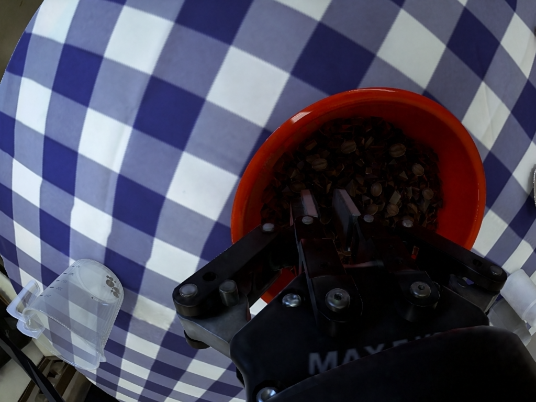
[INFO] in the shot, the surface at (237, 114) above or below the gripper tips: Above.
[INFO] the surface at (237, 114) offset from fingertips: Left by 0.05 meters, up by 0.05 meters, forward by 0.03 meters.
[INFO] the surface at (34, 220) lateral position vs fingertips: Left by 0.28 meters.
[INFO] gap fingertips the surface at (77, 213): 0.21 meters.
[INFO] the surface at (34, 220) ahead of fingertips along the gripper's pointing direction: 0.03 meters.
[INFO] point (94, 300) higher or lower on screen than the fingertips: Lower.
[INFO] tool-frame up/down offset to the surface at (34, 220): Down by 0.04 meters.
